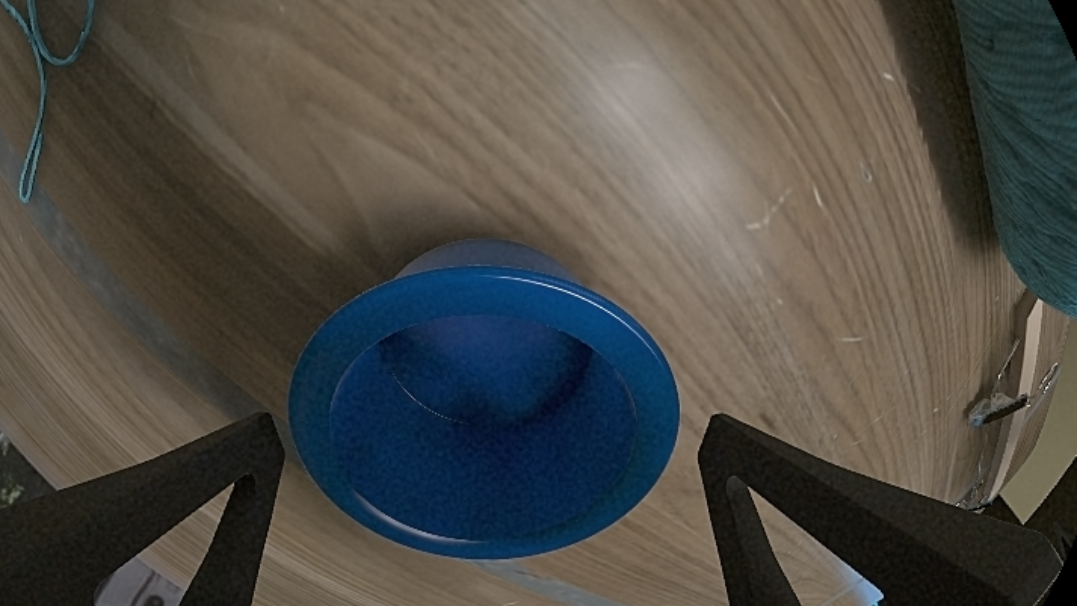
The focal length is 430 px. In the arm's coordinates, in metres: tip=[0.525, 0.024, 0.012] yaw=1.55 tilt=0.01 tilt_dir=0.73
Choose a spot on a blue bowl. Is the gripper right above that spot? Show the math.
Blue bowl: at (420, 405)
Spot straight below the gripper: (490, 352)
Gap right in the picture: about -0.023 m
Gap up in the picture: about -0.019 m
Picture right, in the arm's axes = (cos(yaw), sin(yaw)) = (cos(1.55), sin(1.55)) = (0.021, 1.000)
Picture up, in the arm's axes = (-sin(yaw), cos(yaw)) = (-1.000, 0.021)
Move = gap right * picture right + gap up * picture up = -0.023 * (0.021, 1.000) + (-0.019) * (-1.000, 0.021) = (0.019, -0.023) m
Target = tip + move = (0.525, 0.024) + (0.019, -0.023) = (0.544, 0.001) m
Distance to move = sqrt(0.019^2 + (-0.023)^2) = 0.030 m
Lined up (within 0.02 m)? 0.030 >= 0.02, so no
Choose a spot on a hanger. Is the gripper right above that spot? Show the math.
Hanger: at (970, 420)
Spot straight below the gripper: (490, 352)
Gap right in the picture: about 0.305 m
Gap up in the picture: about -0.068 m
Picture right, in the arm's axes = (cos(yaw), sin(yaw)) = (cos(1.55), sin(1.55)) = (0.021, 1.000)
Picture up, in the arm's axes = (-sin(yaw), cos(yaw)) = (-1.000, 0.021)
Move = gap right * picture right + gap up * picture up = 0.305 * (0.021, 1.000) + (-0.068) * (-1.000, 0.021) = (0.074, 0.304) m
Target = tip + move = (0.525, 0.024) + (0.074, 0.304) = (0.599, 0.328) m
Distance to move = sqrt(0.074^2 + 0.304^2) = 0.313 m
Lined up (within 0.02 m)? 0.313 >= 0.02, so no
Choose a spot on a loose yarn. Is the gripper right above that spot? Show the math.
Loose yarn: at (29, 154)
Spot straight below the gripper: (490, 352)
Gap right in the picture: about -0.179 m
Gap up in the picture: about 0.079 m
Picture right, in the arm's axes = (cos(yaw), sin(yaw)) = (cos(1.55), sin(1.55)) = (0.021, 1.000)
Picture up, in the arm's axes = (-sin(yaw), cos(yaw)) = (-1.000, 0.021)
Move = gap right * picture right + gap up * picture up = -0.179 * (0.021, 1.000) + 0.079 * (-1.000, 0.021) = (-0.083, -0.177) m
Target = tip + move = (0.525, 0.024) + (-0.083, -0.177) = (0.442, -0.153) m
Distance to move = sqrt((-0.083)^2 + (-0.177)^2) = 0.195 m
Lined up (within 0.02 m)? 0.195 >= 0.02, so no
